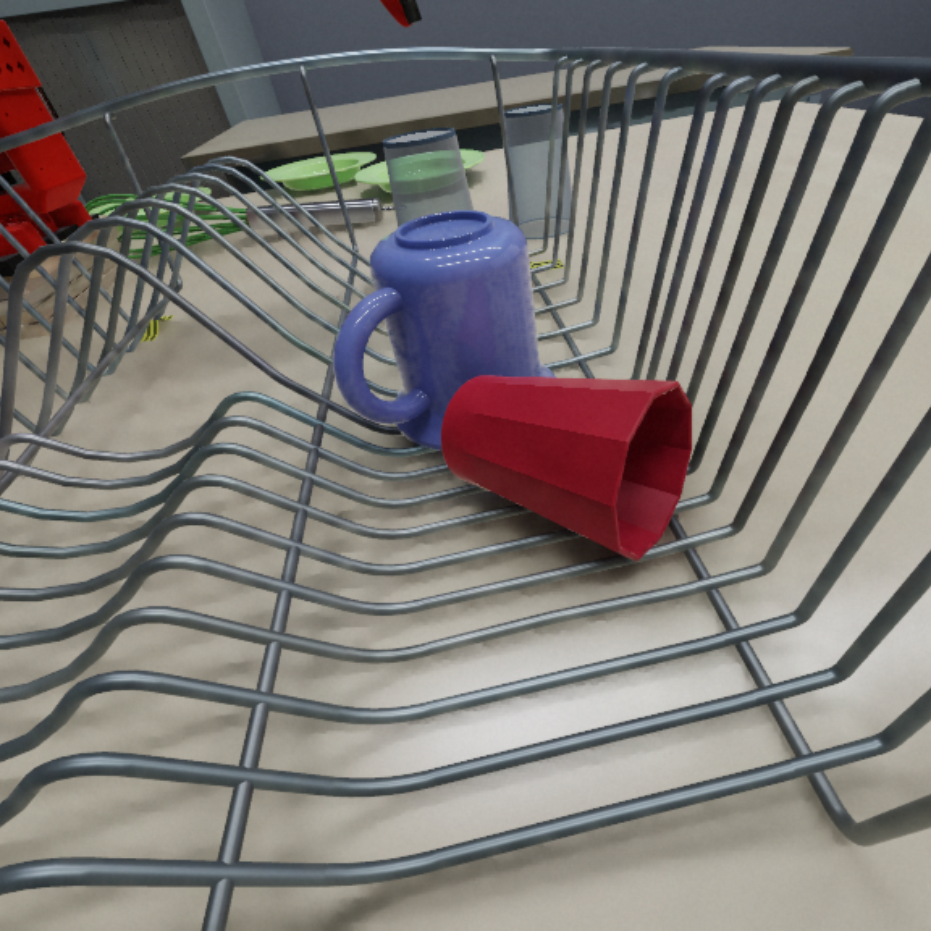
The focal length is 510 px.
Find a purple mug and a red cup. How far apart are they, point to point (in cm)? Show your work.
Purple mug: pixel (476, 288), depth: about 13.9 cm
Red cup: pixel (584, 480), depth: about 10.6 cm
Gap in the image plane: about 5.7 cm
Depth gap = 13.9 - 10.6 = 3.3 cm
Total distance = sqrt(gap in the image plane^2 + depth gap^2) = sqrt(5.7^2 + 3.3^2) = 6.6 cm
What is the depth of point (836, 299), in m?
0.224
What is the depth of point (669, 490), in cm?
13.4
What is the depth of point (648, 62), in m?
0.166
